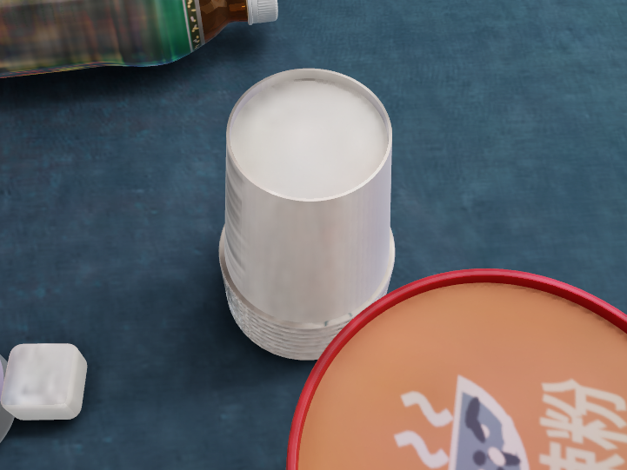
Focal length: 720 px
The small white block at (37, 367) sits 290 mm from the camera.
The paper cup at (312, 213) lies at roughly 227 mm from the camera.
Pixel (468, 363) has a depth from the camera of 201 mm.
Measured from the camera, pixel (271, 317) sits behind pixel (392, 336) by 84 mm.
